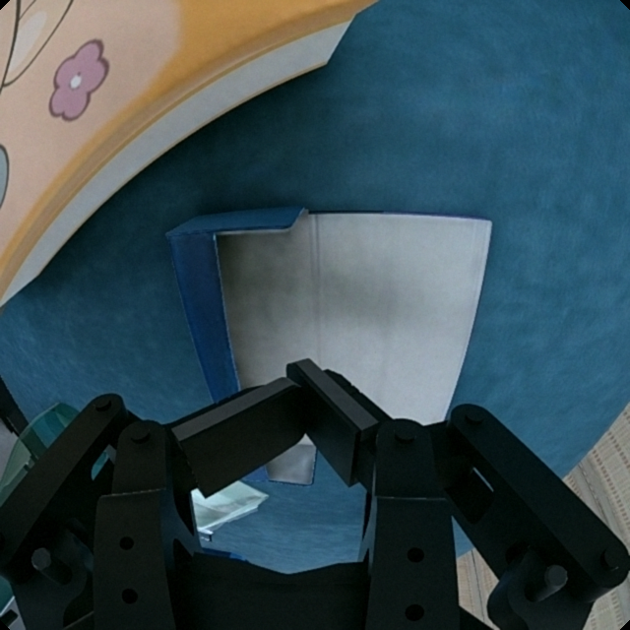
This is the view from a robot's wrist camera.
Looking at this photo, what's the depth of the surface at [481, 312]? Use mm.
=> The surface at [481, 312] is at a depth of 146 millimeters.
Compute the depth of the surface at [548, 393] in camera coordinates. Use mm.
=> The distance from the camera to the surface at [548, 393] is 173 millimeters.
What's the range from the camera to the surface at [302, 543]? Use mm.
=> The camera sees the surface at [302, 543] at a depth of 342 millimeters.
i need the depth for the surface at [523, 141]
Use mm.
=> The surface at [523, 141] sits 100 millimeters from the camera.
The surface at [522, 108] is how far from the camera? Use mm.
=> The camera's distance to the surface at [522, 108] comes out to 92 millimeters.
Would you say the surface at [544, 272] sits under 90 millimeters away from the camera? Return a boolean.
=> false
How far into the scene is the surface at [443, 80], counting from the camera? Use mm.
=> The range from the camera to the surface at [443, 80] is 93 millimeters.
